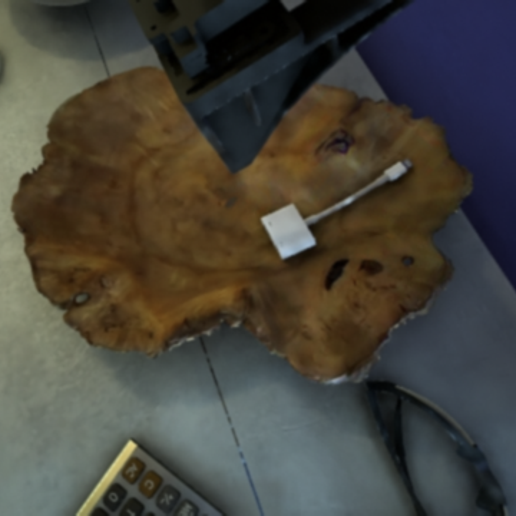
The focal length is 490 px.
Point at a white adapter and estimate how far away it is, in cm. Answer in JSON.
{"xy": [284, 238], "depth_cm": 35.6}
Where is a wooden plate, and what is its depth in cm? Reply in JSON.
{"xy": [102, 179], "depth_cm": 38.9}
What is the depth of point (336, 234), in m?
0.358
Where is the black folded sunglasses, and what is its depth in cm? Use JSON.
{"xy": [498, 503], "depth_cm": 26.9}
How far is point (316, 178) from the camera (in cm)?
36.6
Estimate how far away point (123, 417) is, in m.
0.338
